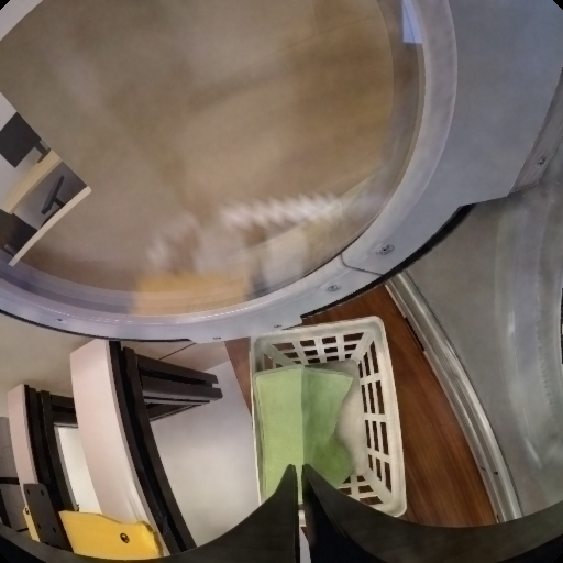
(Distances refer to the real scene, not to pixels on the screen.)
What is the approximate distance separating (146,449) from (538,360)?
0.294m

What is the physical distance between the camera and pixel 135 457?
0.475 feet

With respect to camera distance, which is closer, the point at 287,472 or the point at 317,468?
the point at 287,472

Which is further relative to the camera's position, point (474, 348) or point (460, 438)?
point (460, 438)

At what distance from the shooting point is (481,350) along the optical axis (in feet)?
0.456

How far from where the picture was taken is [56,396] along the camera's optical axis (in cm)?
24.5

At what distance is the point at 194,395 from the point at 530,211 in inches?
13.83

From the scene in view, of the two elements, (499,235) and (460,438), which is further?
(460,438)

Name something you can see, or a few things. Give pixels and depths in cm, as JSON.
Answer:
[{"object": "white basket", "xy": [352, 405], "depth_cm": 21.5}]

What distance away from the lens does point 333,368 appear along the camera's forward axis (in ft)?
0.762

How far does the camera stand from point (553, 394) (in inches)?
3.84

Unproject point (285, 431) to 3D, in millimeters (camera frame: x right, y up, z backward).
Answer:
(3, -102, -163)

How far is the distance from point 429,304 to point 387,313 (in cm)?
5.2

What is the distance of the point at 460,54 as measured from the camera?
0.102 feet

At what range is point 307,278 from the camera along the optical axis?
0.389 ft

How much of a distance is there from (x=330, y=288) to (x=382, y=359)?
0.294ft

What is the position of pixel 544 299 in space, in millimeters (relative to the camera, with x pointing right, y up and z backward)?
(144, -10, -97)

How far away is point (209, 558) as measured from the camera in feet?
0.072
